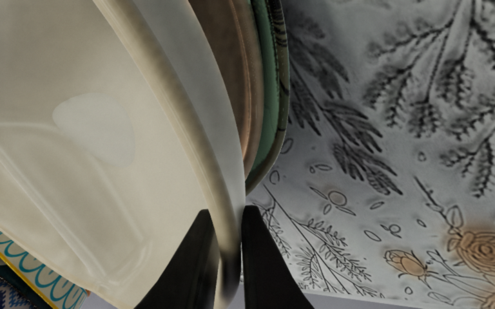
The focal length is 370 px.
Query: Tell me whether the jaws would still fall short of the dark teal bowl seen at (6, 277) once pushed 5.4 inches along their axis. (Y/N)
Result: Y
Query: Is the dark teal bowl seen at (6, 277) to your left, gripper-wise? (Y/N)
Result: Y
